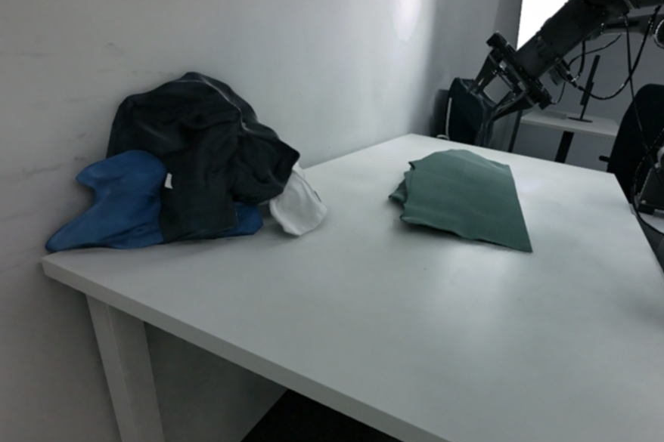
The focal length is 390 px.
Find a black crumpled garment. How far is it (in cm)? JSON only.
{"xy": [231, 158], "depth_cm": 59.3}
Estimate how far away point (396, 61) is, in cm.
136.2
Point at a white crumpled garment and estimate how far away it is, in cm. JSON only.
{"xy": [298, 196], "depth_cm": 67.3}
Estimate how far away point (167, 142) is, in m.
0.537
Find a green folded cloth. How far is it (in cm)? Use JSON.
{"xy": [493, 214], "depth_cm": 82.0}
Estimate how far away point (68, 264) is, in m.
0.486
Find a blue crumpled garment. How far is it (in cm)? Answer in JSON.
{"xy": [115, 214], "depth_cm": 52.5}
